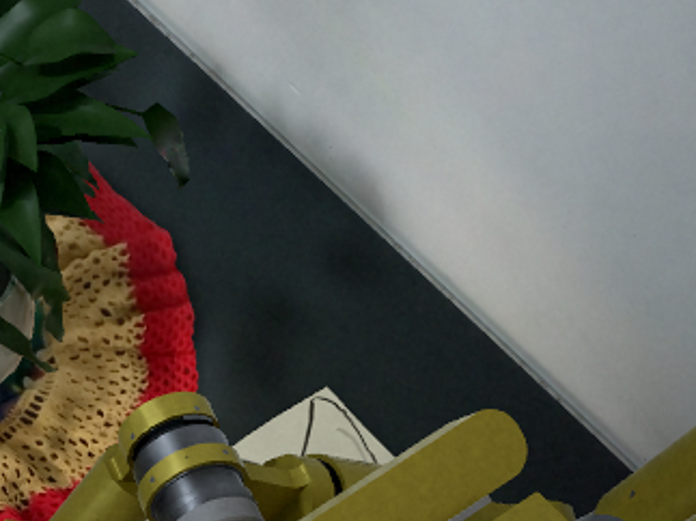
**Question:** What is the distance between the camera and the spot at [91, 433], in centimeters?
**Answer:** approximately 465 cm

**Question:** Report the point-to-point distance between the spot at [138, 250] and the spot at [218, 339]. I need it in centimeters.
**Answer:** approximately 9 cm

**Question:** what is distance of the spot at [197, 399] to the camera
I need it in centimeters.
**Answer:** approximately 415 cm

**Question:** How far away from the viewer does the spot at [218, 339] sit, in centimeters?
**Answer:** approximately 471 cm

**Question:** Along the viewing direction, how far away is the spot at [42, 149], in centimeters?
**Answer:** approximately 461 cm

